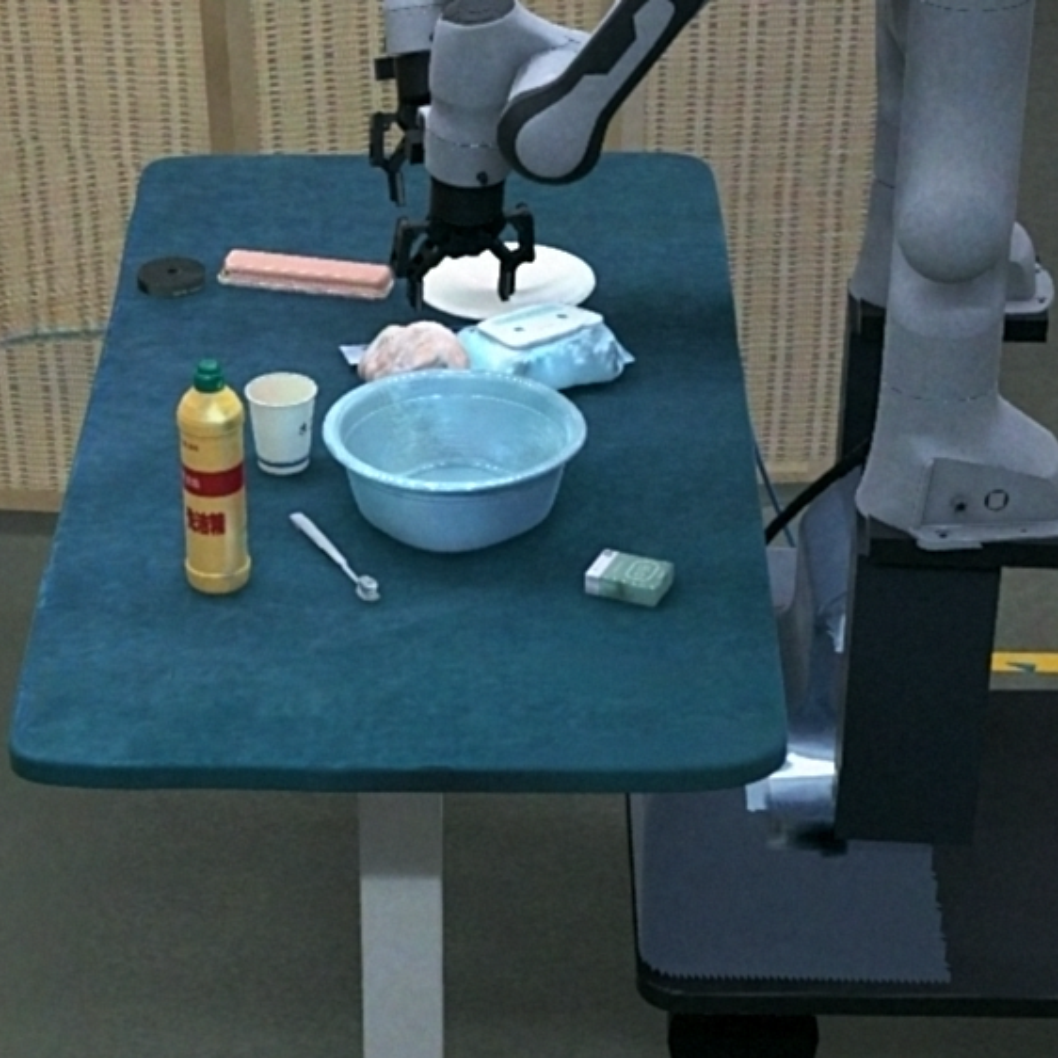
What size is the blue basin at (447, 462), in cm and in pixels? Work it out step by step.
Real span ≈ 22.4 cm
Opposite edges: (339, 460), (568, 460)
Span in the image = 568 - 339 = 229 px
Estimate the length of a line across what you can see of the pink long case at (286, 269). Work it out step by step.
Real span ≈ 20.0 cm
Opposite edges: (222, 263), (391, 281)
Span in the image = sqrt((391 - 222)^2 + (281 - 263)^2) = 170 px
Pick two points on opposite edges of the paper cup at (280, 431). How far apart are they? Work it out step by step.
Real span ≈ 10.7 cm
Opposite edges: (280, 372), (280, 473)
Span in the image = 473 - 372 = 101 px
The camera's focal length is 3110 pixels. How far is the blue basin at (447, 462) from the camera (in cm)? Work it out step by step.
Distance = focal length * real span / span in the image = 3110 * 22.4 / 229 = 304.2 cm
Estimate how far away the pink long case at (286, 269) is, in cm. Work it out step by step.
Distance = focal length * real span / span in the image = 3110 * 20.0 / 170 = 365.9 cm
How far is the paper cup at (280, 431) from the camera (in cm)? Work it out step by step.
Distance = focal length * real span / span in the image = 3110 * 10.7 / 101 = 329.5 cm
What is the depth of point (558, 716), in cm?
283.7
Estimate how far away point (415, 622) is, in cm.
298.7
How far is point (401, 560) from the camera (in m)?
3.088
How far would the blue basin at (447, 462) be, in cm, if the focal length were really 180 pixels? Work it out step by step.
Distance = focal length * real span / span in the image = 180 * 22.4 / 229 = 17.6 cm
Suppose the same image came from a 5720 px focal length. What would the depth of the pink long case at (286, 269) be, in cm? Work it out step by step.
Distance = focal length * real span / span in the image = 5720 * 20.0 / 170 = 672.9 cm
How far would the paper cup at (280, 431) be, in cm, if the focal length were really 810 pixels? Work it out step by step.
Distance = focal length * real span / span in the image = 810 * 10.7 / 101 = 85.8 cm
